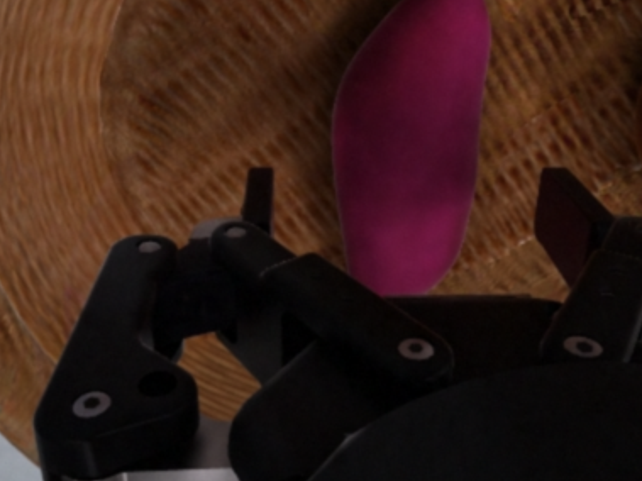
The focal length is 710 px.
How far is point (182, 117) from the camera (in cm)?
23.9
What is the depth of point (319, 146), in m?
0.242
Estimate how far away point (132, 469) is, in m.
0.106
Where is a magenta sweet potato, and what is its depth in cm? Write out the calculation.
Location: (422, 207)
Endpoints: (332, 122), (479, 137)
Span in the image = √((479 - 332)² + (137 - 122)²) = 148 px
Physical span ≈ 4.4 cm
Depth = focal length · physical span / span in the image = 710 · 4.4 / 148 = 21.1 cm
